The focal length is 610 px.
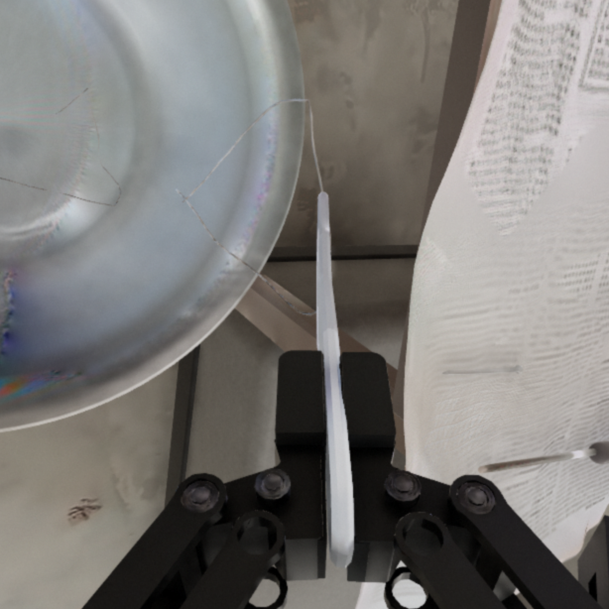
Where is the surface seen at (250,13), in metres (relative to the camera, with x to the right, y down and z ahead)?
(-0.033, -0.176, 0.366)

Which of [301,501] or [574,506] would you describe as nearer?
[301,501]

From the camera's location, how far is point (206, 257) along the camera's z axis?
449 millimetres

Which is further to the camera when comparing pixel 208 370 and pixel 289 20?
pixel 208 370

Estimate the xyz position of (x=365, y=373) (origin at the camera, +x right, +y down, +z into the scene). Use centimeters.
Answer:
(1.0, 1.2, 10.2)

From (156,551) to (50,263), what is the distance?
41.4cm

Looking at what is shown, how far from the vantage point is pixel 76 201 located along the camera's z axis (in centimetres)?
44.2

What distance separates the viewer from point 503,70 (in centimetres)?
21.0

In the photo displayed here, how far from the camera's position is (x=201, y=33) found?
0.407m

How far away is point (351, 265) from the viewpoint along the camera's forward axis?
0.796 metres

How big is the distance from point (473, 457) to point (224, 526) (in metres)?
0.241

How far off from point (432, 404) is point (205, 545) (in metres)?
0.191

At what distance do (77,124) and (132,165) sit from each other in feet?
0.166

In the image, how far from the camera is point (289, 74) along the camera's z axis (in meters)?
0.389

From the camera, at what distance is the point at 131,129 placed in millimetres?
446

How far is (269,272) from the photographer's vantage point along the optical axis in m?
0.713

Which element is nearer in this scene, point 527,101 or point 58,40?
point 527,101
